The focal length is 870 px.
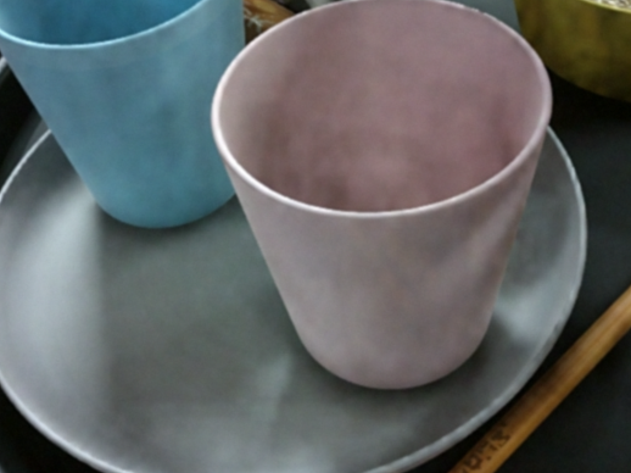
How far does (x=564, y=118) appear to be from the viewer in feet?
1.016

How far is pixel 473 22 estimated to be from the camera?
0.695 feet

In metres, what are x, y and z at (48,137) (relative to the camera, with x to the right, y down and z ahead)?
(-0.093, -0.035, 0.299)

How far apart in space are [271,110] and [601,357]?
11.3 cm

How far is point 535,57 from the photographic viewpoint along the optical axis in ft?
0.646

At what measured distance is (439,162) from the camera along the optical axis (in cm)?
24.8

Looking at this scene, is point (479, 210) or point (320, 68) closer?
point (479, 210)

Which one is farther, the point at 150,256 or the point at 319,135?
the point at 150,256

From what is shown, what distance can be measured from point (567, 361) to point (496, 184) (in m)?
0.084

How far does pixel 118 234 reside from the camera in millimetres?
292

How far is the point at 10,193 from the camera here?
11.20 inches

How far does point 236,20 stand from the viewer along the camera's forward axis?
24.7 centimetres

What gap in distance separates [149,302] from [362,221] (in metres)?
0.120

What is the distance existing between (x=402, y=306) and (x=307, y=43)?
2.88 inches

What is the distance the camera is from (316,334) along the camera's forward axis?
22.5 centimetres

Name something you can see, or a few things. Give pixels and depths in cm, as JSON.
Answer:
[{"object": "pink cup", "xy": [409, 270], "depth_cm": 18.6}]

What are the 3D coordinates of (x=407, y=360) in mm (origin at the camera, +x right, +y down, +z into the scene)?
(23, 32, 222)

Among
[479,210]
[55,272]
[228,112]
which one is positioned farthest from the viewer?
[55,272]
